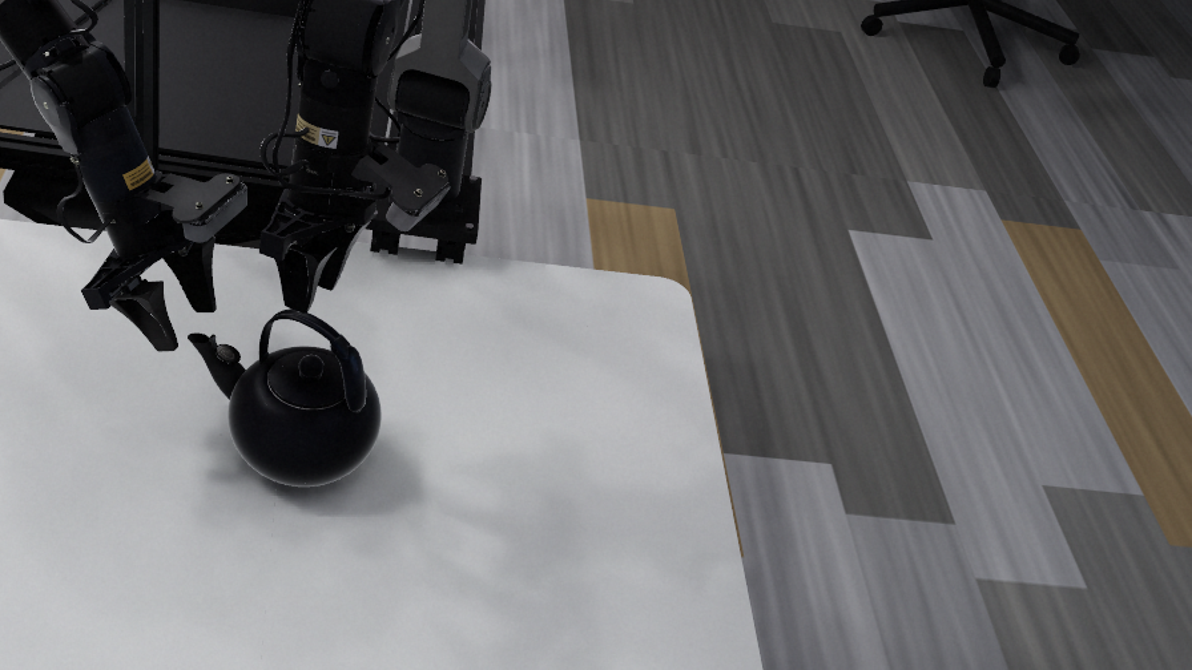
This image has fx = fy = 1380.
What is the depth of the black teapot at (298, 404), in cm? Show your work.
Physical size ≈ 14.9 cm
Edge pixels: (264, 324), (332, 481)
Size in pixels = √((332 - 264)² + (481 - 324)²) = 171 px
Distance = focal length × physical size / size in pixels = 1380 × 14.9 / 171 = 120.2 cm
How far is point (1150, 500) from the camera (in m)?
2.54
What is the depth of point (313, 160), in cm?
106.6
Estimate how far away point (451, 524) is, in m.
1.22
